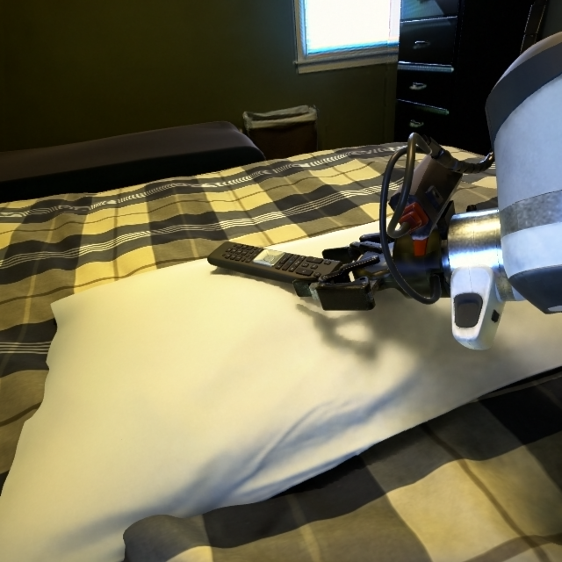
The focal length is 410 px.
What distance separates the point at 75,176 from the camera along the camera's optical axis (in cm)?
174.1

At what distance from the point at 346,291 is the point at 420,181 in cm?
12.3

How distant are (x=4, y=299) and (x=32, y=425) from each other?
364 mm

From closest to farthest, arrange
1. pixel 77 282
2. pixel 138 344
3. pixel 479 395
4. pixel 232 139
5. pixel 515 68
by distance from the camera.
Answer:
pixel 515 68 < pixel 479 395 < pixel 138 344 < pixel 77 282 < pixel 232 139

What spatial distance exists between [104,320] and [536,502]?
20.95 inches

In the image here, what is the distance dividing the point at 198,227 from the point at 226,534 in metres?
0.685

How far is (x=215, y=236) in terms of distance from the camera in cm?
88.4

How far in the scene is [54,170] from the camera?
70.64 inches

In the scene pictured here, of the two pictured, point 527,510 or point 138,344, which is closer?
point 527,510

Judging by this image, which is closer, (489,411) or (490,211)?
(490,211)

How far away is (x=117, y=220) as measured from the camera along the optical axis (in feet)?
3.230

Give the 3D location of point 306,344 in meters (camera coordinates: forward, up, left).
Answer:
(0.445, -0.070, -0.028)

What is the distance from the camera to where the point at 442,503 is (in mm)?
343

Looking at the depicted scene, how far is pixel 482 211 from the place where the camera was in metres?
0.371

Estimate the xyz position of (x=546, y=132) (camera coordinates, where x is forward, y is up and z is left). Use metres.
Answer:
(0.248, 0.091, -0.162)

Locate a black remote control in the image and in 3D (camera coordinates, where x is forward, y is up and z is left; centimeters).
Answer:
(283, 262), at (50.9, 2.4, -0.3)

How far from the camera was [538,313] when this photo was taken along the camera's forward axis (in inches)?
19.32

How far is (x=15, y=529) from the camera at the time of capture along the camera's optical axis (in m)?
0.346
